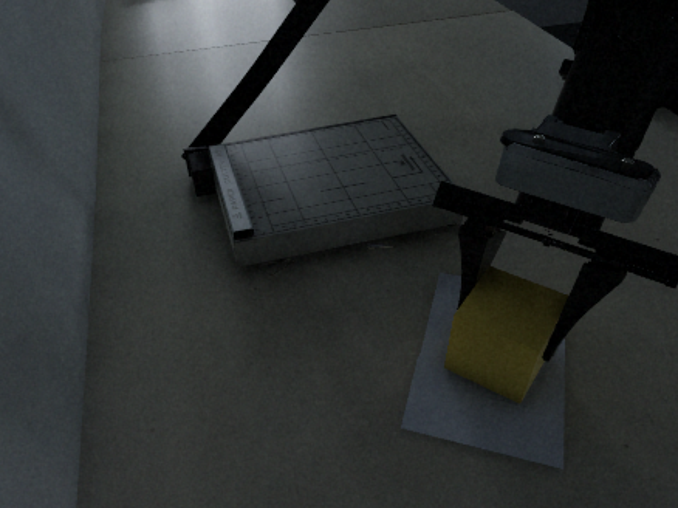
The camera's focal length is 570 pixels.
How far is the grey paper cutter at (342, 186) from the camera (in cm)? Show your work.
Real size: about 22.2 cm
Opposite edges: (221, 206), (444, 170)
Size in pixels = sqrt((444 - 221)^2 + (206 - 170)^2) = 226 px
Depth = focal length * real size / size in pixels = 570 * 22.2 / 226 = 56.0 cm
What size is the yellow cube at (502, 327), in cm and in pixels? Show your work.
Real size: about 8.2 cm
Opposite edges: (481, 385), (521, 278)
Size in pixels = sqrt((521 - 481)^2 + (385 - 278)^2) = 114 px
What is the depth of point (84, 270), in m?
0.513
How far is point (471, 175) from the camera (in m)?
0.620
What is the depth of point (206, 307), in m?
0.491
